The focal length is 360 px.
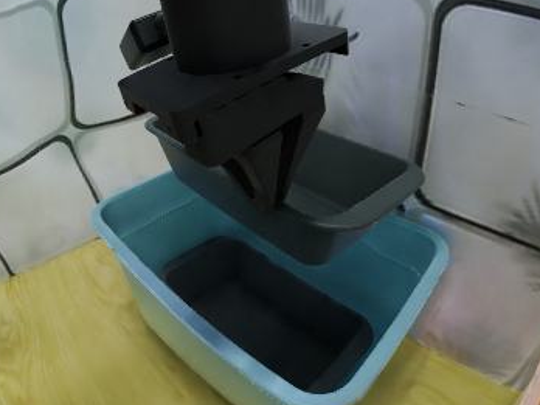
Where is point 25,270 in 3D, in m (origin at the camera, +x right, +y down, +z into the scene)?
(-0.407, 0.126, 0.494)

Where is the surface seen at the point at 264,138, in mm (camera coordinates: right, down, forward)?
(-2, -27, 148)

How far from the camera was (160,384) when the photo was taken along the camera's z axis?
1.193 feet

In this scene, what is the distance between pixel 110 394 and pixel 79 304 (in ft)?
0.506

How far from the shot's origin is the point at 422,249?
0.320 m

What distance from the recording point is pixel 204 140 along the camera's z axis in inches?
5.04

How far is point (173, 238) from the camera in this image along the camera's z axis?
0.444 meters

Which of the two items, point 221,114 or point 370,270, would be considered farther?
point 370,270

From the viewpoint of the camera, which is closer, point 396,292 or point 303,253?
point 303,253

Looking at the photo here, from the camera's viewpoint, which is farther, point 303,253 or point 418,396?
point 418,396

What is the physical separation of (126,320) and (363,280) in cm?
31.0

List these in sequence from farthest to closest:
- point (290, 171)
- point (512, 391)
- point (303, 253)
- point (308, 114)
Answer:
point (512, 391)
point (303, 253)
point (290, 171)
point (308, 114)

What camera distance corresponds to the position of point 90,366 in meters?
0.372

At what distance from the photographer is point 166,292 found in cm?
26.4

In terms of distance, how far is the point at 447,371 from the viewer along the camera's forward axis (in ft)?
1.162

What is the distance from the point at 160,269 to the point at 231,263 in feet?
0.332

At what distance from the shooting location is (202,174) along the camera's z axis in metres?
0.285

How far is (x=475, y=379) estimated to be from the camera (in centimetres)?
33.7

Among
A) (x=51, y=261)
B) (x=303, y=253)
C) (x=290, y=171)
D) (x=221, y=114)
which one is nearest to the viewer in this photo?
(x=221, y=114)

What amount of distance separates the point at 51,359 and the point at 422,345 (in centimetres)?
46.5

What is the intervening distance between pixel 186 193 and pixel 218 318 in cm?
16.3

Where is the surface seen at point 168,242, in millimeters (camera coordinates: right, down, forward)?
(-129, 53, 441)

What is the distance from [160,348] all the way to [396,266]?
29.5cm
